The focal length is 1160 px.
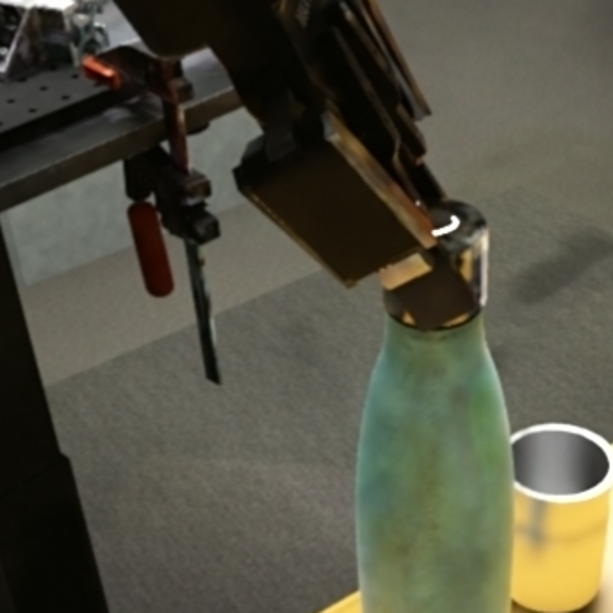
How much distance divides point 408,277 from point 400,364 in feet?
0.187

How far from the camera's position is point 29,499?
0.884 meters

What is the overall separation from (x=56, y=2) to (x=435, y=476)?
0.498 metres

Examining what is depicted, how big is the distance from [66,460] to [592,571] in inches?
18.17

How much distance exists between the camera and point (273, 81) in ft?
1.111

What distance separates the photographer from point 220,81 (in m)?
0.799

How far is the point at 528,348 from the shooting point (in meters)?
2.076

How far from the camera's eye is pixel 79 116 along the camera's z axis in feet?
2.484

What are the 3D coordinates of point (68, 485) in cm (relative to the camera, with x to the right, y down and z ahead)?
(-18.9, 14.2, 90.8)

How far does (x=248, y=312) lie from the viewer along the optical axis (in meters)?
2.246

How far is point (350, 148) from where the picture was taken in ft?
1.046

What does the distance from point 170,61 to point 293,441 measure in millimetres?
1252

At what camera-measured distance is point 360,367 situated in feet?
6.772

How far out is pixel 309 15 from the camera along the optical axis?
36.3cm

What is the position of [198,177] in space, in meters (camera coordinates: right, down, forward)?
(-0.070, -0.083, 0.758)

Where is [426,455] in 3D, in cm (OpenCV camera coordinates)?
(4.5, 5.6, 43.2)
